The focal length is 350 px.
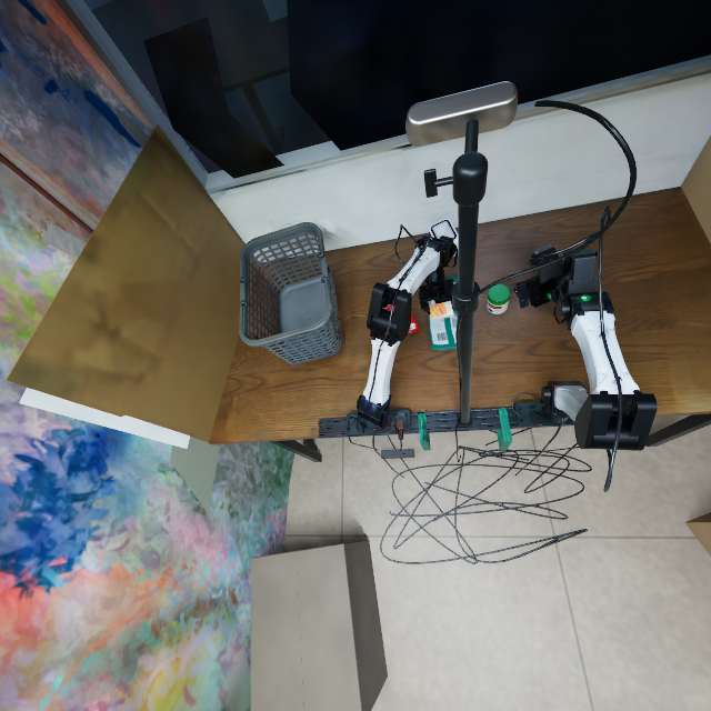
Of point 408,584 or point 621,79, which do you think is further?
point 408,584

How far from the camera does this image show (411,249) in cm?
139.4

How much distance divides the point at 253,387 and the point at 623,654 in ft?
5.491

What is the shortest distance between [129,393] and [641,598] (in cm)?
192.8

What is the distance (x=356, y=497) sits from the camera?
1.761 meters

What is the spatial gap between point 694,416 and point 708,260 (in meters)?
0.525

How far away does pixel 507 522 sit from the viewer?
1.550m

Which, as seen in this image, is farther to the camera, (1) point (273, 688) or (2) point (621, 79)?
(1) point (273, 688)

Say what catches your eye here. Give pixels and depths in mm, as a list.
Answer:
- black cable (632,171): 288 mm
- grey plastic basket (299,332): 1013 mm

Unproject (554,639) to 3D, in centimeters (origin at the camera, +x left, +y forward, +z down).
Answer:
(-76.6, 135.0, 109.0)

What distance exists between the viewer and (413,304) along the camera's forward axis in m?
1.282

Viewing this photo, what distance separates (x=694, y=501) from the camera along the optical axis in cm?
141.6

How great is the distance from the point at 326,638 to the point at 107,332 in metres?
1.182

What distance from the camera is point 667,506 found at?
143.3 centimetres

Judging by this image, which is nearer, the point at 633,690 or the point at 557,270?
the point at 557,270

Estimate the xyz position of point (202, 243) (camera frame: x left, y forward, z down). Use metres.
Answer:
(0.537, 1.236, -0.392)

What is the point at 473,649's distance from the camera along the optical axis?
1399mm

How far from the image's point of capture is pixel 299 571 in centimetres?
129.6
